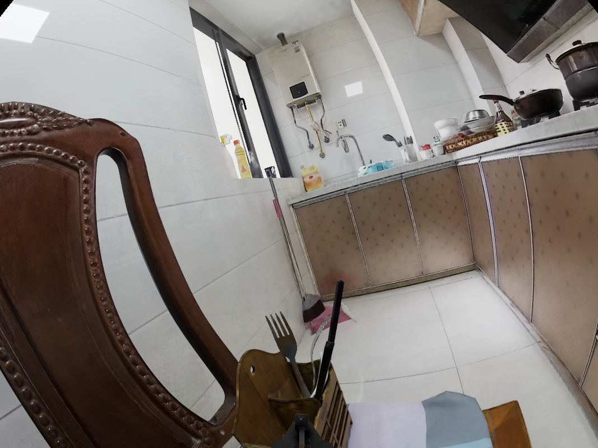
> Figure out whether the metal fork at pixel (288, 344) lies left or right of the hand.
left
> If the end effector travels 3 inches straight along where it's pointed, does it stop short of the metal fork at pixel (288, 344)? Answer yes or no.
yes
